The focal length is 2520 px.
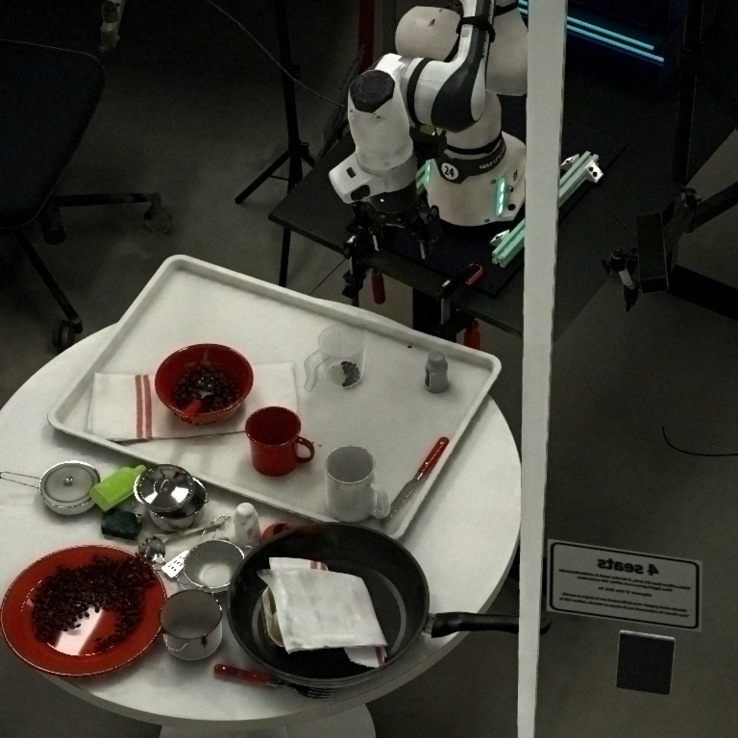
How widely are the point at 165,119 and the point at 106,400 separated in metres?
1.75

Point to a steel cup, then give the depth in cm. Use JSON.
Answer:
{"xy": [192, 616], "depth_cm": 391.1}

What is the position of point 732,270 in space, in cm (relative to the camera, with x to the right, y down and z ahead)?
(78.7, -21.3, 545.3)

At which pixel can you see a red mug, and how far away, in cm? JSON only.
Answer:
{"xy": [265, 438], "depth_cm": 415.2}

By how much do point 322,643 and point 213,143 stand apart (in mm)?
2234

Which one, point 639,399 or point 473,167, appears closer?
point 473,167

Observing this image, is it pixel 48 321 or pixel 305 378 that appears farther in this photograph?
pixel 48 321

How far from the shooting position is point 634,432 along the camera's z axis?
5135mm

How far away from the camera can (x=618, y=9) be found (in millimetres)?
4584

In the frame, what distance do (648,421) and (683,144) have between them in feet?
2.91

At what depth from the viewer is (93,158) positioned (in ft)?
18.90

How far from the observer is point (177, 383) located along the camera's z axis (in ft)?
13.88

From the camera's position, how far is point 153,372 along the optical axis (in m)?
4.28

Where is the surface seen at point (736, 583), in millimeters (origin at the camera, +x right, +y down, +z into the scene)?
(708, 414, 4859)

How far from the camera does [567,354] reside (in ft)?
17.37

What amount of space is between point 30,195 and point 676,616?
2290 millimetres

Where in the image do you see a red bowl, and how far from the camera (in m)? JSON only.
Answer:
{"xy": [173, 366], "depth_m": 4.222}

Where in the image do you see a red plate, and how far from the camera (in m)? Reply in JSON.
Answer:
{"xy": [75, 649], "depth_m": 3.881}

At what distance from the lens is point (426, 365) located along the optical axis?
420.0cm

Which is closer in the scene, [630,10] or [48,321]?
[630,10]

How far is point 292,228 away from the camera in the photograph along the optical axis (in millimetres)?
4442

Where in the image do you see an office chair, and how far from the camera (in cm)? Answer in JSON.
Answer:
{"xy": [41, 141], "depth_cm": 520.7}
